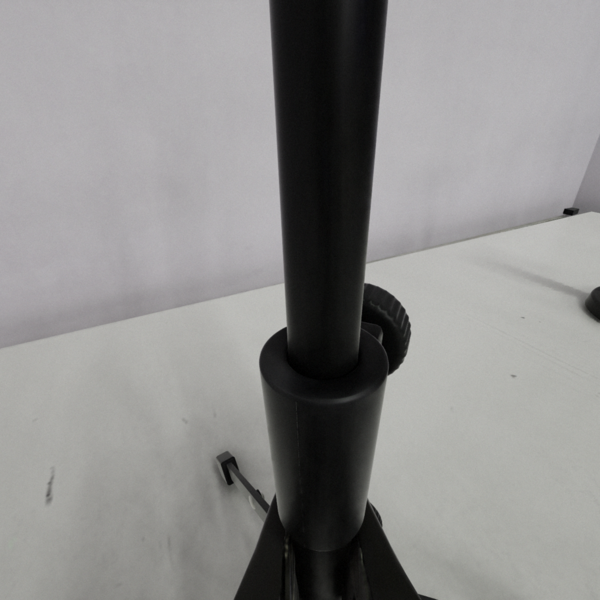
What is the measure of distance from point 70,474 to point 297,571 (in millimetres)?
199

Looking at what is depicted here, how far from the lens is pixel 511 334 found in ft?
1.034

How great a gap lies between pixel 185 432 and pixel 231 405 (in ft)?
0.121

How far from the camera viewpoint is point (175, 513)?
179mm

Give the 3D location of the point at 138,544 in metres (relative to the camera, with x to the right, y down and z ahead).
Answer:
(-0.084, 0.127, 0.167)

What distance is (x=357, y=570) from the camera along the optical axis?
0.062 m

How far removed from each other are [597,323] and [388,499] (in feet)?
1.007

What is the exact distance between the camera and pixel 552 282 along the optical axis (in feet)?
1.338

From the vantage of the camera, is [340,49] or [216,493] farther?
[216,493]

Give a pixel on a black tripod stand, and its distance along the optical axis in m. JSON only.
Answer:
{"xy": [327, 242], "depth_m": 0.033}

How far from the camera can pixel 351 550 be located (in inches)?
2.66

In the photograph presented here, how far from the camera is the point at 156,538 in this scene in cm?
16.9

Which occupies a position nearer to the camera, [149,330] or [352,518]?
[352,518]

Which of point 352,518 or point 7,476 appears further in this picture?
point 7,476

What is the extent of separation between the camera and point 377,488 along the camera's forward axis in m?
0.189

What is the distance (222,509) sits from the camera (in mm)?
180

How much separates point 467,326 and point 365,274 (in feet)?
0.500

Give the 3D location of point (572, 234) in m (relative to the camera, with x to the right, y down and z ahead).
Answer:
(0.479, -0.115, 0.562)
